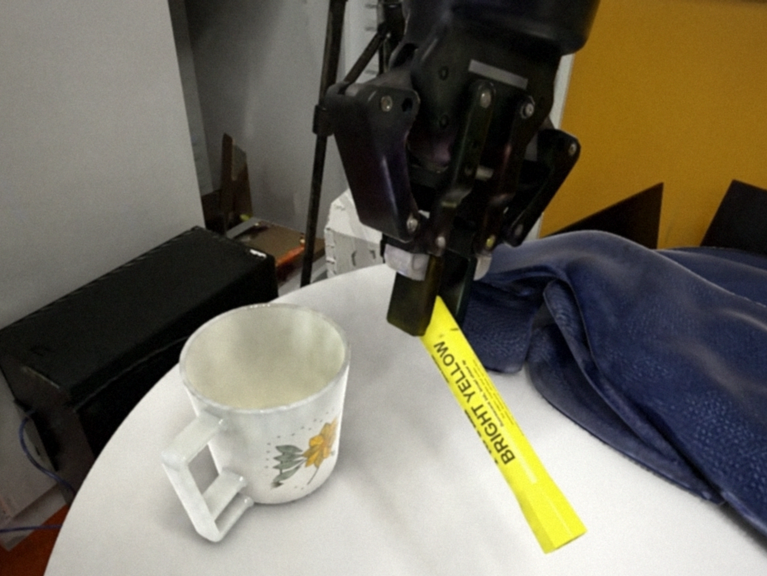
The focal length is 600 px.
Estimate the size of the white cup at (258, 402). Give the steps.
Real size ≈ 13.0 cm
Opposite edges: (236, 520), (278, 303)
Size in the image = √((278 - 236)² + (520 - 303)²) = 221 px
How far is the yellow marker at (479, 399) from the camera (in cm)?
24.9
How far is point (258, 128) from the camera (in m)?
1.88
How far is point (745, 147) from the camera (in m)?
1.39
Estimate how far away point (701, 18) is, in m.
1.31
